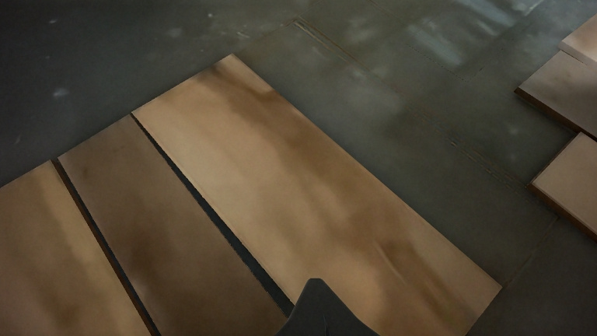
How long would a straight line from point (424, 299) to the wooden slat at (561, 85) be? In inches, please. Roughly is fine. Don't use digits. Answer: Seven inches.
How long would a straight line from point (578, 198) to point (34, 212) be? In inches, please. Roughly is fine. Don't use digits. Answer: Twelve inches.
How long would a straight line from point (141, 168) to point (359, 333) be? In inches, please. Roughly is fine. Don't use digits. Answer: Seven inches.
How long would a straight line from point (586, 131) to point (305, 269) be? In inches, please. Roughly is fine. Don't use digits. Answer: Eight inches.
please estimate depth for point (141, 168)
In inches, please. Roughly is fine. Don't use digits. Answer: Seven inches.
